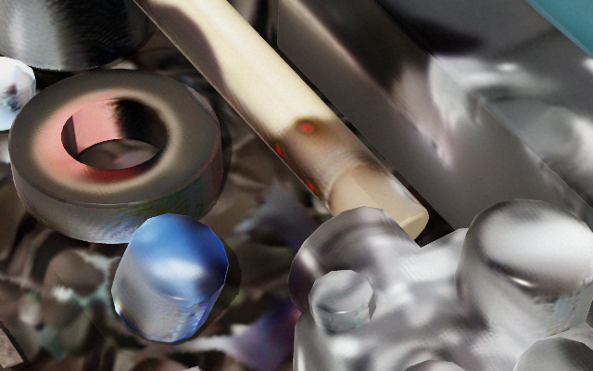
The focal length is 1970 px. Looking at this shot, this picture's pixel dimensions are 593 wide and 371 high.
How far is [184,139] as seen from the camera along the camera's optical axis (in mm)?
627

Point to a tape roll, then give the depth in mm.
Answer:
[152,99], 641 mm

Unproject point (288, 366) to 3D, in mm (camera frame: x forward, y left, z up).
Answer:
(581, 2, -53)

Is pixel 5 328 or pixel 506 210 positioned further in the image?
pixel 5 328

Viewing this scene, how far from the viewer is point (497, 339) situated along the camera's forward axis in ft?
1.74

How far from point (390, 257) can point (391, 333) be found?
0.092ft

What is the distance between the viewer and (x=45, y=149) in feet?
2.04

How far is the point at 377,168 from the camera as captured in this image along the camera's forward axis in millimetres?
612

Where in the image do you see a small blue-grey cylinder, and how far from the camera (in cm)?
[178, 277], 57.8 cm

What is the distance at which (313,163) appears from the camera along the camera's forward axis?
61.2 centimetres

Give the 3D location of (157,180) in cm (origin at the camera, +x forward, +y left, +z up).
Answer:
(61.3, 4.3, 0.2)

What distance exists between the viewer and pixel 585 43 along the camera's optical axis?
0.61 m

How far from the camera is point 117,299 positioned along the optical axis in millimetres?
592

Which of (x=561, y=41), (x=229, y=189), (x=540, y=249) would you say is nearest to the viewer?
(x=540, y=249)

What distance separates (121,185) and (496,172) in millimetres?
116

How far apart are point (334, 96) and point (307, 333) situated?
0.474 feet

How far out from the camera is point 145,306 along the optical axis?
0.58 meters

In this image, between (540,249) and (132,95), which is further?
(132,95)

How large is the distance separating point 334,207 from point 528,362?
0.396ft
